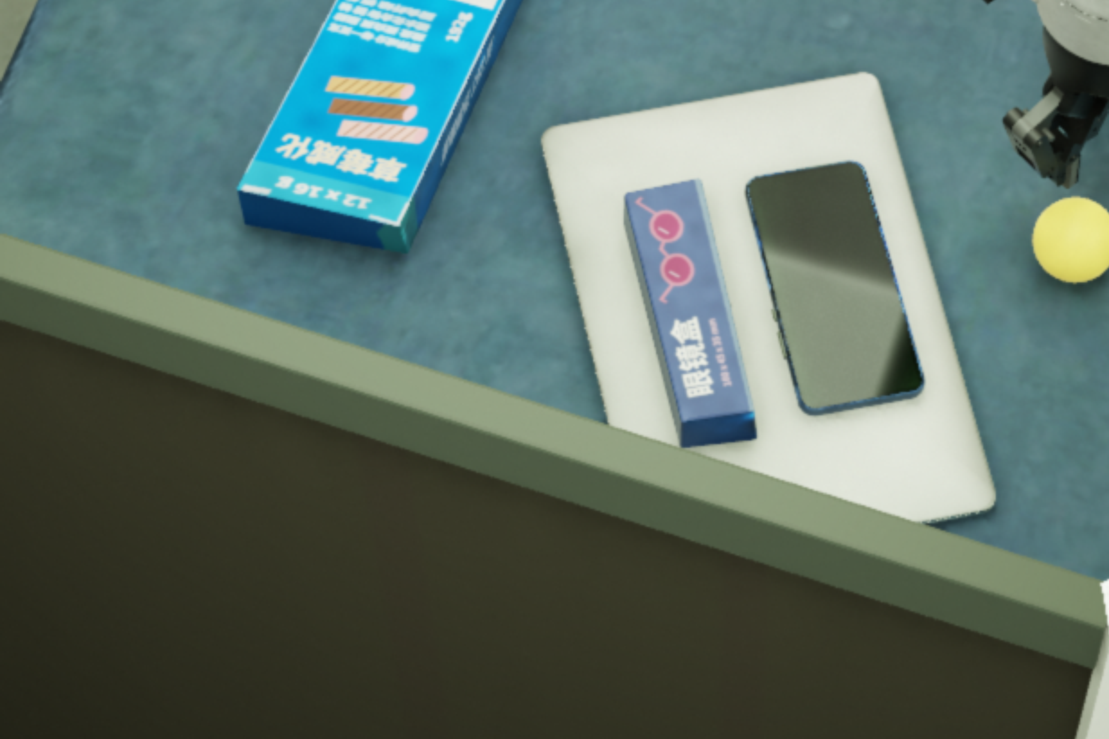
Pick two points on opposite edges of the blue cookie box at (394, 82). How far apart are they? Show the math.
True size ≈ 10.6 cm
Edge pixels: (311, 45), (469, 116)
Size in pixels = √((469 - 311)² + (116 - 45)²) = 173 px
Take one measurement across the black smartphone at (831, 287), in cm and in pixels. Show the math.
True size ≈ 7.7 cm
Edge pixels: (773, 304), (894, 270)
Size in pixels = √((894 - 773)² + (304 - 270)²) = 126 px
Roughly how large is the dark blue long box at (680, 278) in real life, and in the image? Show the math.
True size ≈ 16.1 cm
Edge pixels: (659, 187), (718, 444)
Size in pixels = √((718 - 659)² + (444 - 187)²) = 264 px
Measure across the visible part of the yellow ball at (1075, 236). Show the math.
True size ≈ 5.0 cm
Edge pixels: (1075, 197), (1075, 282)
Size in pixels = 282 - 197 = 85 px
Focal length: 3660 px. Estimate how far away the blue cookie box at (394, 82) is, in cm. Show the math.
Distance from the camera = focal length · true size / size in pixels = 3660 · 10.6 / 173 = 224.3 cm
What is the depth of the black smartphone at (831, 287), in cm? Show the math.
Distance from the camera = focal length · true size / size in pixels = 3660 · 7.7 / 126 = 223.7 cm
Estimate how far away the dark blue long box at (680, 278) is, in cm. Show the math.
Distance from the camera = focal length · true size / size in pixels = 3660 · 16.1 / 264 = 223.2 cm
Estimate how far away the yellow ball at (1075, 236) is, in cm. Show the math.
Distance from the camera = focal length · true size / size in pixels = 3660 · 5.0 / 85 = 215.3 cm
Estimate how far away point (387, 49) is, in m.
2.226
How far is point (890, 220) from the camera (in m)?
2.205
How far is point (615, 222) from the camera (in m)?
2.200
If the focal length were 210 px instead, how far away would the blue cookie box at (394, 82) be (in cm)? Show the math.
Distance from the camera = focal length · true size / size in pixels = 210 · 10.6 / 173 = 12.9 cm
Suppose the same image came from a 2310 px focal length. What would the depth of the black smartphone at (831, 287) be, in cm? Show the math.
Distance from the camera = focal length · true size / size in pixels = 2310 · 7.7 / 126 = 141.2 cm
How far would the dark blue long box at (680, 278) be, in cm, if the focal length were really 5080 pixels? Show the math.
Distance from the camera = focal length · true size / size in pixels = 5080 · 16.1 / 264 = 309.8 cm
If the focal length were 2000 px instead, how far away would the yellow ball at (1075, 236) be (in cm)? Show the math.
Distance from the camera = focal length · true size / size in pixels = 2000 · 5.0 / 85 = 117.6 cm
